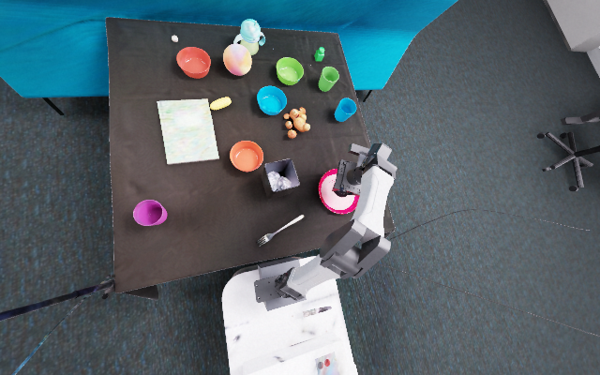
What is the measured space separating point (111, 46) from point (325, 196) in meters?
0.97

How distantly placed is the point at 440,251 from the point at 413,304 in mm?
435

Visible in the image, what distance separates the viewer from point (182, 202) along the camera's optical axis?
756 mm

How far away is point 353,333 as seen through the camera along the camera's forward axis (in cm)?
134.5

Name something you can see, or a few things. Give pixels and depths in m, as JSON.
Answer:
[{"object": "blue cup", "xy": [346, 109], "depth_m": 0.988}, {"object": "black bin", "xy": [287, 164], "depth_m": 0.799}, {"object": "sippy cup", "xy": [252, 49], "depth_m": 0.929}, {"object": "red bowl", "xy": [193, 67], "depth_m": 0.879}]

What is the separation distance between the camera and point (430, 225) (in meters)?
1.67

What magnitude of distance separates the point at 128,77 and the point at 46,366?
1287mm

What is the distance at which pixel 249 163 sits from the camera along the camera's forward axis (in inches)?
33.29

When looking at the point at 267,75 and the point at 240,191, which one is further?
the point at 267,75

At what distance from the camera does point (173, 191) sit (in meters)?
0.76

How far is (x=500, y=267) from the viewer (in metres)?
1.75

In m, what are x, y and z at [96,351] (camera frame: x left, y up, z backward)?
(0.939, -0.754, -1.029)

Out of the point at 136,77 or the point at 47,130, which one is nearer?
the point at 136,77

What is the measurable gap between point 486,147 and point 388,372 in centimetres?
200.0

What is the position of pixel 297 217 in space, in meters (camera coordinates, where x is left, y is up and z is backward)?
(0.009, -0.112, -0.848)

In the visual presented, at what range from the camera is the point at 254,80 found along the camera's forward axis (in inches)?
36.99

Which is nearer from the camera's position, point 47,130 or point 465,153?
point 47,130

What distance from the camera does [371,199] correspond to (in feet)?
1.61
